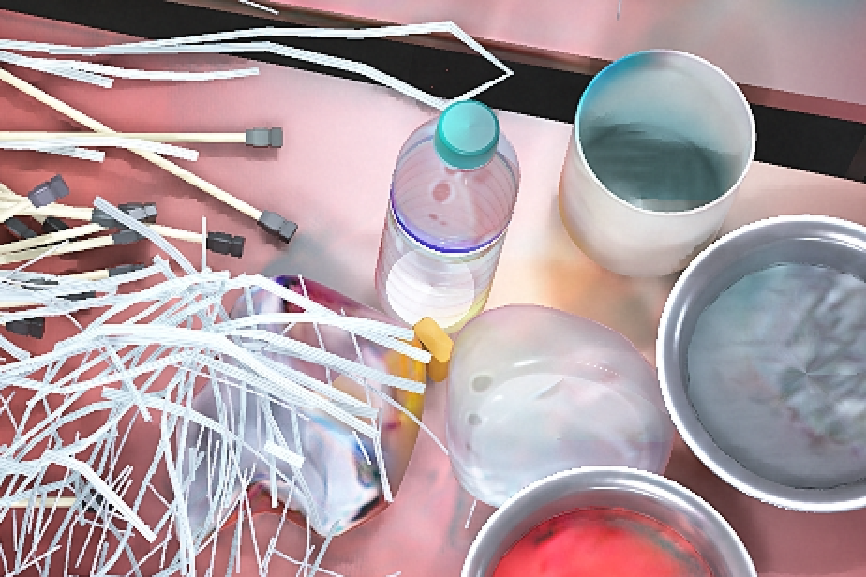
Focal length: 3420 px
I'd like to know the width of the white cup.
About 0.3 ft across.
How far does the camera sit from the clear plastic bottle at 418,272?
Roughly 6.0 ft.
